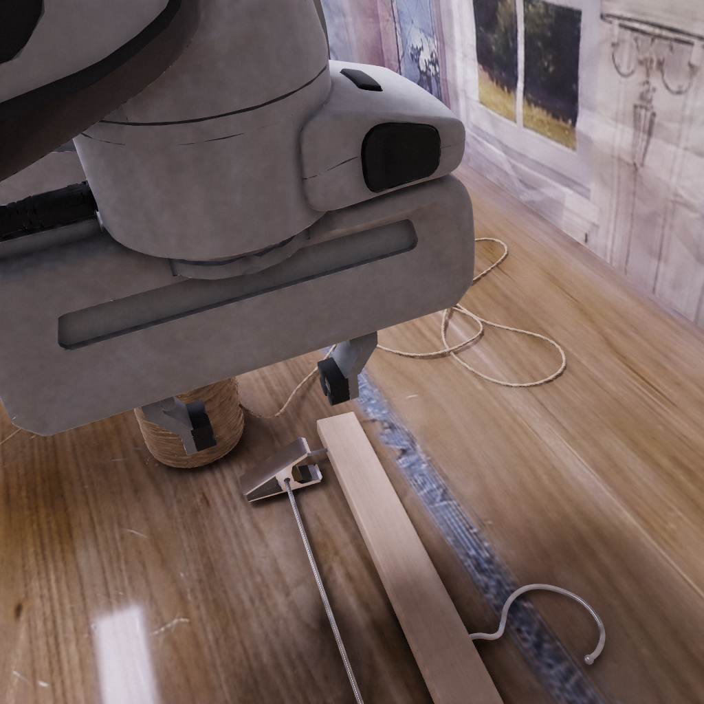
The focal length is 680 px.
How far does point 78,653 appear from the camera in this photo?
0.37 meters

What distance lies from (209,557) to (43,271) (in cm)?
23.9

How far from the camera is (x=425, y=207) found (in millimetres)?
264

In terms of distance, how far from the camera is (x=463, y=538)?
16.04 inches

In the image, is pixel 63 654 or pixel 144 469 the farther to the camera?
pixel 144 469

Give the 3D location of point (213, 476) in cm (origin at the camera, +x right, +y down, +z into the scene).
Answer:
(-9.4, 8.5, 46.0)

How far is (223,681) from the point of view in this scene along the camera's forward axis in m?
0.35

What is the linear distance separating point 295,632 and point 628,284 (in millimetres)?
412

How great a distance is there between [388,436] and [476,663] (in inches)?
6.79

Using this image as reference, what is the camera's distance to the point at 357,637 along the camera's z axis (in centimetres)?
36.5

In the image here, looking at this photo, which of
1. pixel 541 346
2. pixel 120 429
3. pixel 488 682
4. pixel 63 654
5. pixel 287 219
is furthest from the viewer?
pixel 541 346

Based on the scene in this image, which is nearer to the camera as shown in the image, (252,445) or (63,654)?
(63,654)

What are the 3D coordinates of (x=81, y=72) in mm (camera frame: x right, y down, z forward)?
(-54, -56, 135)

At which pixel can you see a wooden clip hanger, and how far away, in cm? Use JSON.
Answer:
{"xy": [458, 663], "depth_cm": 33.6}

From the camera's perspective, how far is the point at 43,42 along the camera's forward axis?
0.420 ft

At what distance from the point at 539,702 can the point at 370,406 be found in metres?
0.23

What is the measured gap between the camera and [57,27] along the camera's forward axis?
12.9cm

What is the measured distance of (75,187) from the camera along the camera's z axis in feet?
0.76
